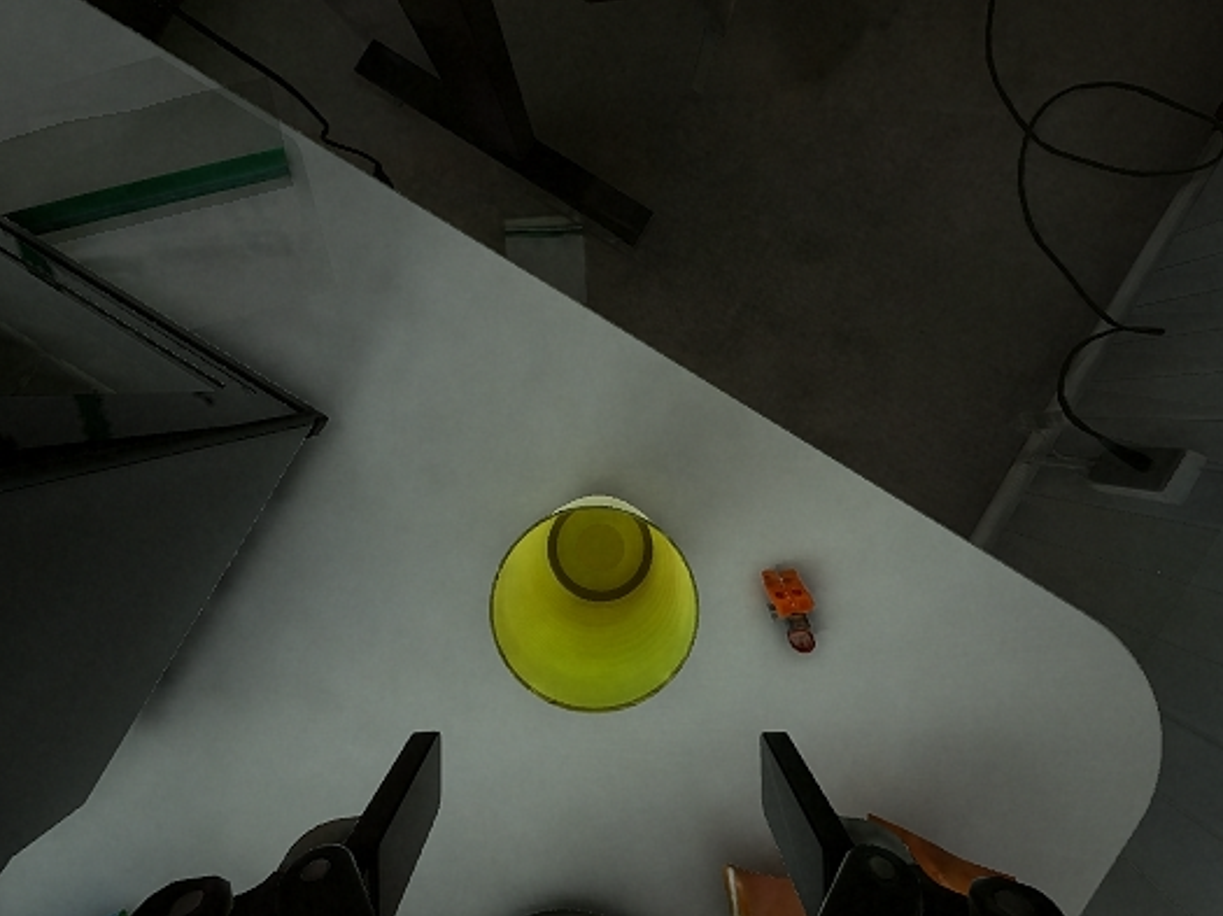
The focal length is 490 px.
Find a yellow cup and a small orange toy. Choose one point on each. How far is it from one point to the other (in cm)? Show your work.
Yellow cup: pixel (590, 632), depth ≈ 23.3 cm
Small orange toy: pixel (800, 635), depth ≈ 25.5 cm
Difference across the image ≈ 10.8 cm
Depth difference = 25.5 - 23.3 = 2.2 cm
Total distance = sqrt(difference across the image^2 + depth difference^2) = sqrt(10.8^2 + 2.2^2) = 11.0 cm
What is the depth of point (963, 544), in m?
0.26
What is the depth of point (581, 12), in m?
1.02
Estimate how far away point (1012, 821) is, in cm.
26.1
